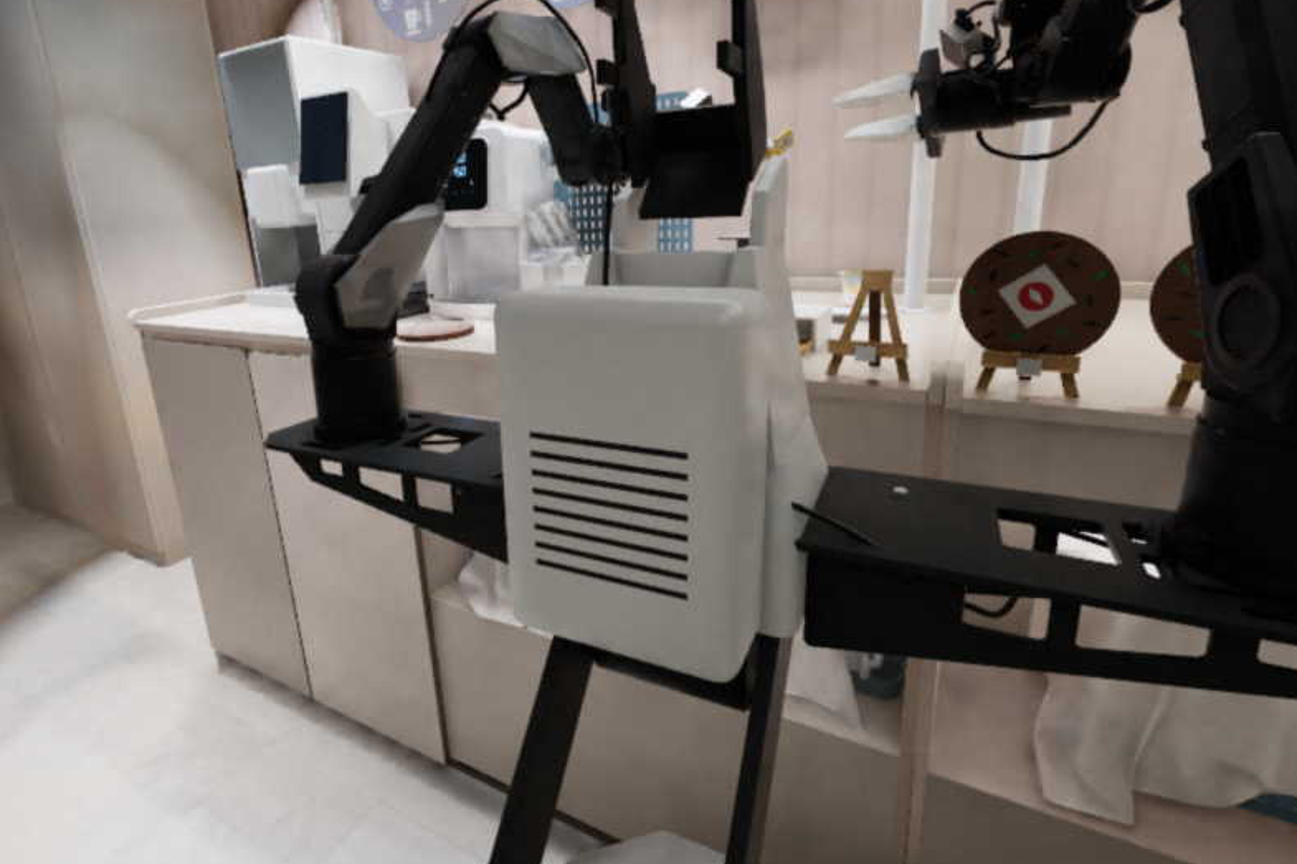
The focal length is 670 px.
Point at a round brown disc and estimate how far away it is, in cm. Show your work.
Position in the image: (1045, 291)
Edge pixels: (1036, 353), (1043, 231)
Apparent size = √((1043 - 1036)² + (353 - 231)²) = 122 px
True size ≈ 12.5 cm
Depth = focal length × true size / apparent size = 670 × 12.5 / 122 = 68.6 cm
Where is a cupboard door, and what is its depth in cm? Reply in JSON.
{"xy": [251, 592], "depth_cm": 157.2}
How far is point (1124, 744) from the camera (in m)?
0.775
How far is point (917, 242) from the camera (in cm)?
110.9
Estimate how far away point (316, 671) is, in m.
1.510
